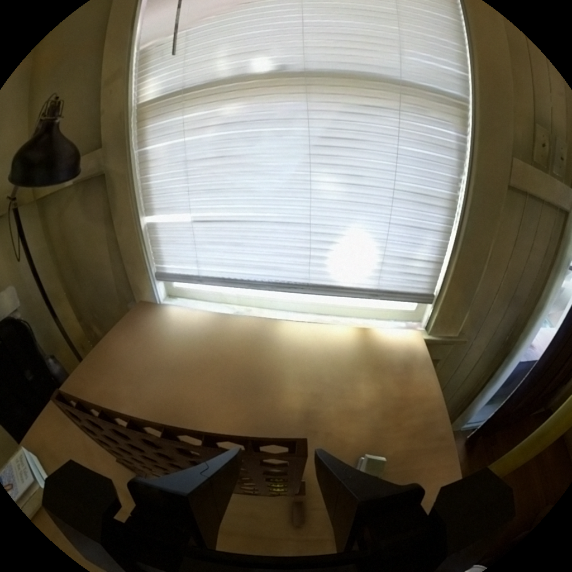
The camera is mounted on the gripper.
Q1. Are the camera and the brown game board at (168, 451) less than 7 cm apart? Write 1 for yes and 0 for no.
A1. 0

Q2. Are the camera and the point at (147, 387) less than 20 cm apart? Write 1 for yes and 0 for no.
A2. 0

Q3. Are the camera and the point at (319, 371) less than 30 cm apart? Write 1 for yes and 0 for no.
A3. 0

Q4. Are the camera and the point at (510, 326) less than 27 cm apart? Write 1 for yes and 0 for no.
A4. 0

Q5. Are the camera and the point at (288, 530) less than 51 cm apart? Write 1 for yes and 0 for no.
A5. 1

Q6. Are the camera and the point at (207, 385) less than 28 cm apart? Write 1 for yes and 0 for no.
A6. 0

